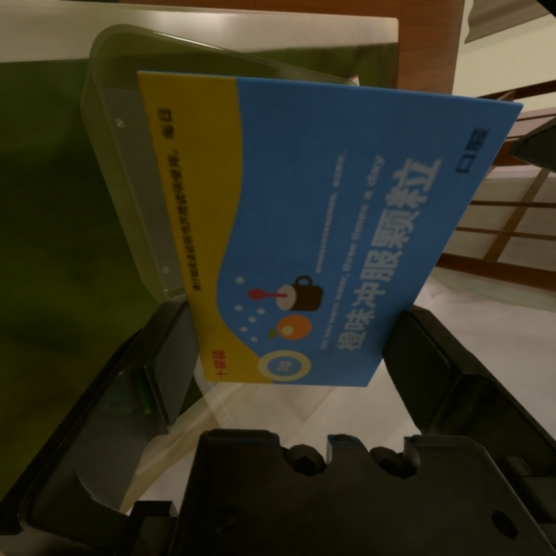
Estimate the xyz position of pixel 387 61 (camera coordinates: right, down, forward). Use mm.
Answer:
(171, -340, 366)

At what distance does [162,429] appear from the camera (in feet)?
0.217

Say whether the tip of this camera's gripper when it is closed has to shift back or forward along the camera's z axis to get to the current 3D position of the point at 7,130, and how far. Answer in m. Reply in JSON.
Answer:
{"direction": "forward", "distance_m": 0.037}

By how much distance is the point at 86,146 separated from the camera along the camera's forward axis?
172mm

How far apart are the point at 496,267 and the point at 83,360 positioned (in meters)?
0.653

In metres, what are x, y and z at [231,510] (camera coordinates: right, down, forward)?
(-0.004, 0.022, 0.023)

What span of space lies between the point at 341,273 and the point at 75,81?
22.4 centimetres

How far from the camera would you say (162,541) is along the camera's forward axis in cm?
2.7

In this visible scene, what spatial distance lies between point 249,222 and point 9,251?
8.03 inches

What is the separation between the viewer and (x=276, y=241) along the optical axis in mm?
65

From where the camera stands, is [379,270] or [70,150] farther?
[70,150]

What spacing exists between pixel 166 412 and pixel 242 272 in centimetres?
4.4

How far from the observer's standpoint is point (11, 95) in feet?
0.473

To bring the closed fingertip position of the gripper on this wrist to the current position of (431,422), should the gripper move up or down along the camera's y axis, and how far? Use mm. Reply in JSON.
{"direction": "down", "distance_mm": 31}

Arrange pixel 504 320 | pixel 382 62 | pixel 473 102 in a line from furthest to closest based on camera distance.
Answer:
1. pixel 382 62
2. pixel 504 320
3. pixel 473 102

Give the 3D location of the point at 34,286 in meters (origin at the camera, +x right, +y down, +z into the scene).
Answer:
(-0.182, 0.007, 0.174)

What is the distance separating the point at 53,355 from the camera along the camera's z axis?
193 millimetres

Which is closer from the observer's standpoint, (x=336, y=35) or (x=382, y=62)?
(x=336, y=35)

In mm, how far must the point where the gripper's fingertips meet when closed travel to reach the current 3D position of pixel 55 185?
191

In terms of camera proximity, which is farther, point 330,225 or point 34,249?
point 34,249

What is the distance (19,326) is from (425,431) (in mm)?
260

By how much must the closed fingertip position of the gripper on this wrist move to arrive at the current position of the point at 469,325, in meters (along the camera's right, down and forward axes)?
(0.256, 0.055, 0.211)

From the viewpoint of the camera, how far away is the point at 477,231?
448 millimetres

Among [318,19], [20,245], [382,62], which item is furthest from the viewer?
[382,62]

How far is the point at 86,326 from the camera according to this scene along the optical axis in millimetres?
203

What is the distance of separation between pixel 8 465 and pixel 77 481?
0.272 metres

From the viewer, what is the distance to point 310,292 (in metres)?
0.076
